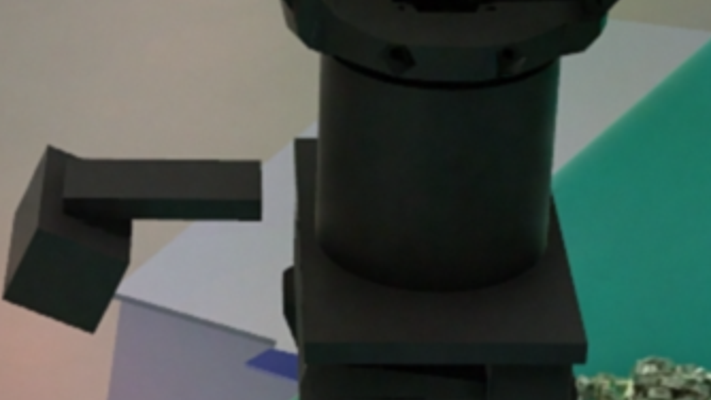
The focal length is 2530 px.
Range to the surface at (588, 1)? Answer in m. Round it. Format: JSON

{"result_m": 0.58}

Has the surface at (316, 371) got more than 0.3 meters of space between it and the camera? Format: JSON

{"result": true}

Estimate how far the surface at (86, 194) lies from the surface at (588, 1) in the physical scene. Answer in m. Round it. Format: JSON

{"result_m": 0.13}

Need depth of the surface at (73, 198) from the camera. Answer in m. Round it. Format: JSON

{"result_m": 0.61}

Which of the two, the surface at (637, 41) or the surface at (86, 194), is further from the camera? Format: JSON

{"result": "surface at (637, 41)"}

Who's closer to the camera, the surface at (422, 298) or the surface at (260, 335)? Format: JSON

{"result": "surface at (422, 298)"}

